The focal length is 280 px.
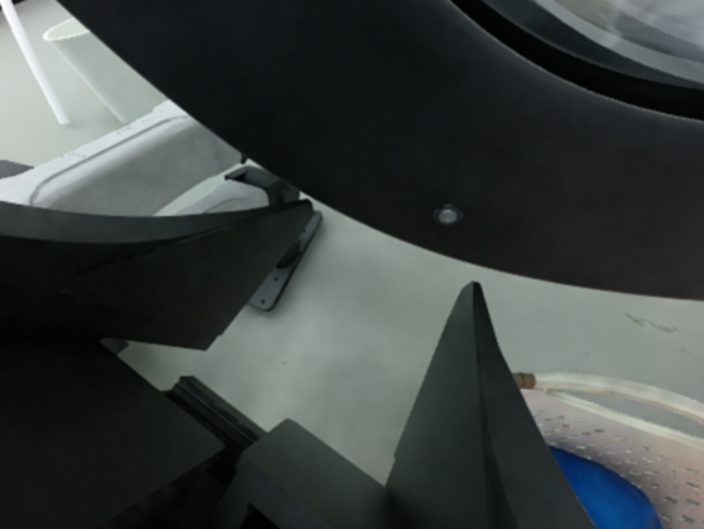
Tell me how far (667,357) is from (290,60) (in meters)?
0.488

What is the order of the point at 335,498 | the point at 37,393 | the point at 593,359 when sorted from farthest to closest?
1. the point at 593,359
2. the point at 335,498
3. the point at 37,393

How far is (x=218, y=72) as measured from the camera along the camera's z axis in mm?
79

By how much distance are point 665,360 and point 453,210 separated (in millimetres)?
415

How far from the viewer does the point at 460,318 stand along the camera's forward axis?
0.101 m

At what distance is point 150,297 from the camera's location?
6.7 cm

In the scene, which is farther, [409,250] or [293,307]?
[409,250]

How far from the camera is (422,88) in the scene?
0.074 metres

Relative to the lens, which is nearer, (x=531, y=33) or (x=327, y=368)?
(x=531, y=33)

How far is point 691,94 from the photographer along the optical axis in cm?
8.2

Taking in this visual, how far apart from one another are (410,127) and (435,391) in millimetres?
80

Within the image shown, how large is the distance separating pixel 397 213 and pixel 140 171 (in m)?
0.194

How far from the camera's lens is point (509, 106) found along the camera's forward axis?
0.245 feet

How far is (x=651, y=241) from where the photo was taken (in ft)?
0.339

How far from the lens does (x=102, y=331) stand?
0.060m

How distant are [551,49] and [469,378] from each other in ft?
0.281

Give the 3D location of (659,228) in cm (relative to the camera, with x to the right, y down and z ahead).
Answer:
(9.5, -1.1, 9.8)

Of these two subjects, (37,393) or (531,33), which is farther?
(531,33)

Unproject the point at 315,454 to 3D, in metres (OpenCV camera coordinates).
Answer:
(-0.012, 0.059, 0.083)

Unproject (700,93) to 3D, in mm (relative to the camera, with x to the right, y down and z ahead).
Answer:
(87, -43, 81)

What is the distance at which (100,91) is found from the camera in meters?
0.687

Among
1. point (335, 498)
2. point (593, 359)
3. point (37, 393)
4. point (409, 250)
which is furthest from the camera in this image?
point (409, 250)

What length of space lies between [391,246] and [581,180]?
0.371 m
